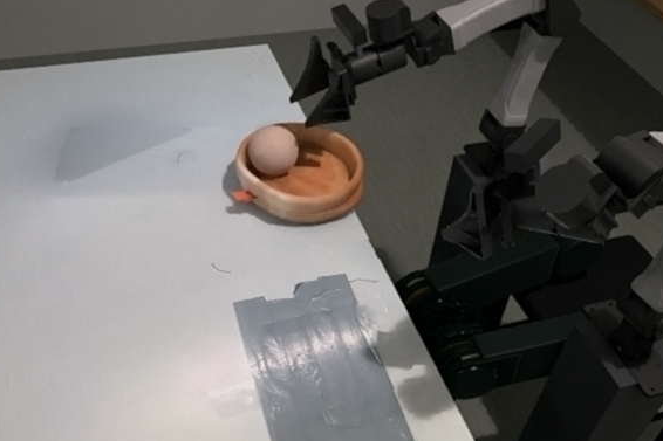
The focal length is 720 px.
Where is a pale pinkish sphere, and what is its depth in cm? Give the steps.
Pixel: (266, 154)
Endpoints: (248, 150), (297, 150)
Span in pixels = 297 - 248 = 49 px
Real span ≈ 8.6 cm
Distance from the camera = focal length · real span / span in pixels = 720 · 8.6 / 49 = 126.4 cm
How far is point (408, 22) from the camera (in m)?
1.194
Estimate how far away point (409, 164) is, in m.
2.669
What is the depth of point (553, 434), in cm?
140.9
